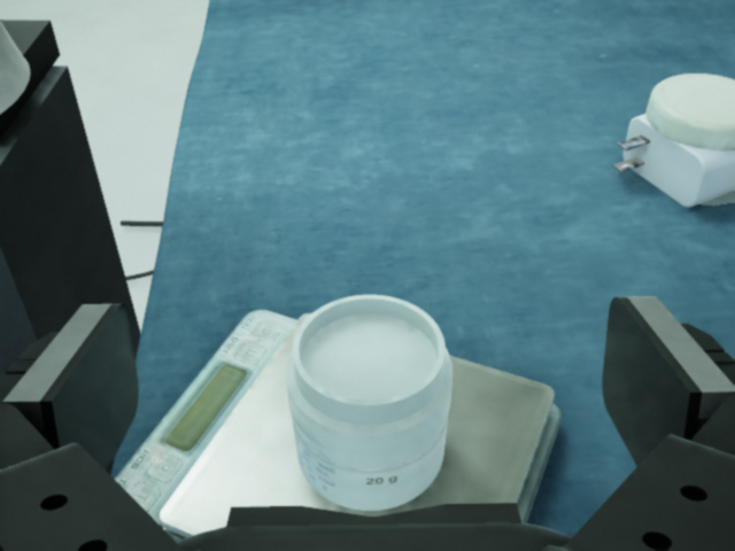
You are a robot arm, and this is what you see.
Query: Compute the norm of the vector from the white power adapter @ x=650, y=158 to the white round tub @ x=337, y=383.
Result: around 9.6 in
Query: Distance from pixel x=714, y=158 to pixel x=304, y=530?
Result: around 13.7 in
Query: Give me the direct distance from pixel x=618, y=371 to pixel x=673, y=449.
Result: around 2.2 in
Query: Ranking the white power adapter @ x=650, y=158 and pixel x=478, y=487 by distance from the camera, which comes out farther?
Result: the white power adapter @ x=650, y=158
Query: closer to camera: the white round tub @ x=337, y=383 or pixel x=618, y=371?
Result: pixel x=618, y=371
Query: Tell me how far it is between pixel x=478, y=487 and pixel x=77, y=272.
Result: around 14.6 in
